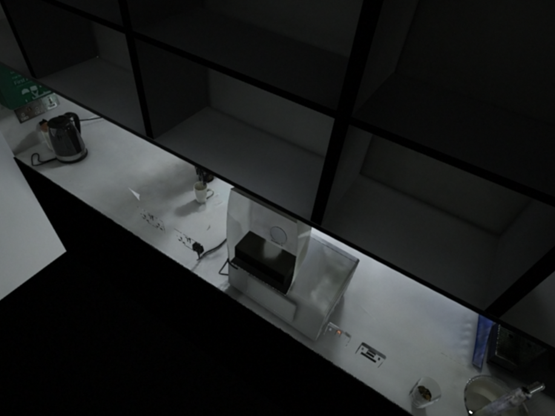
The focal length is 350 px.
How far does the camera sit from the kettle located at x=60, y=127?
about 184.6 centimetres

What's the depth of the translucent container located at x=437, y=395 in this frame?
about 124.5 centimetres

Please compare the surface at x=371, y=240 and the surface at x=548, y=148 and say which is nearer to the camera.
the surface at x=548, y=148

